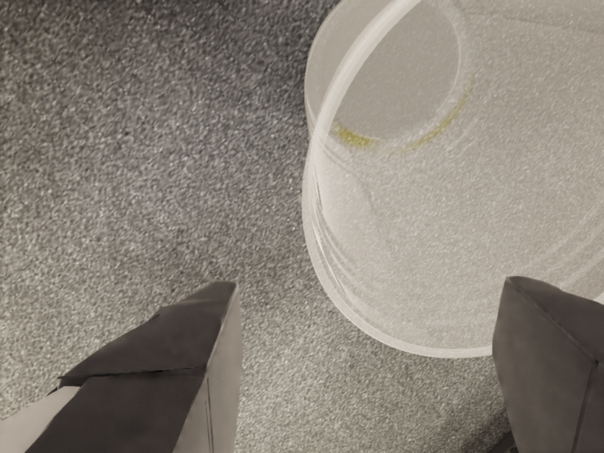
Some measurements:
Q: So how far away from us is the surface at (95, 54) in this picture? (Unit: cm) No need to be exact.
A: About 19 cm
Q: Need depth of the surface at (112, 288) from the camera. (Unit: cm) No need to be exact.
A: About 22 cm
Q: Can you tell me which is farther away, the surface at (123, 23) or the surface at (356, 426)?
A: The surface at (356, 426)
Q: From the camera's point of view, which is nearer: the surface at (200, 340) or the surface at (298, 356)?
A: The surface at (200, 340)
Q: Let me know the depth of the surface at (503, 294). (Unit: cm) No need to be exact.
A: About 8 cm
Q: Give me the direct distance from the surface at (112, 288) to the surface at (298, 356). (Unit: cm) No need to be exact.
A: About 7 cm
